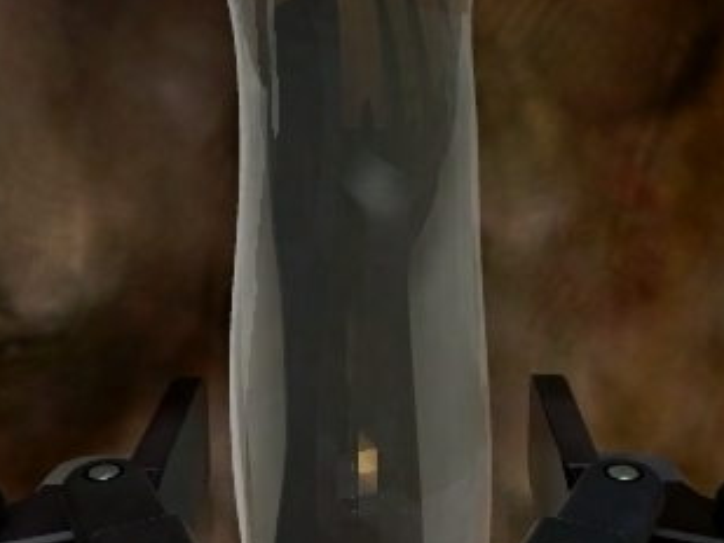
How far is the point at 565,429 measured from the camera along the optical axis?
0.555 ft

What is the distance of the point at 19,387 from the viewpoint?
0.181m

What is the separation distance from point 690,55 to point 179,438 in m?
0.116

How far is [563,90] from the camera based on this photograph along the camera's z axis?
0.639ft

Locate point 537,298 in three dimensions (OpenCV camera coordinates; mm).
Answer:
(36, 5, 208)

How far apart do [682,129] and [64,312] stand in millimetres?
120

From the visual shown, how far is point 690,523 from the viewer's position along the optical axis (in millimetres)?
147

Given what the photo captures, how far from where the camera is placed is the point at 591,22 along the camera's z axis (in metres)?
0.190

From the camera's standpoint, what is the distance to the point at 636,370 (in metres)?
0.209

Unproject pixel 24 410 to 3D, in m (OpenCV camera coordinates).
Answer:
(-0.060, 0.025, 0.188)

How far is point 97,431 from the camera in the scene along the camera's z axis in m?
0.207

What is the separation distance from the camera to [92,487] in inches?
5.84

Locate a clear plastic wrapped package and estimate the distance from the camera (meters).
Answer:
(322, 450), 0.169 meters

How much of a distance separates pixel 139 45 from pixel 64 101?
17 mm
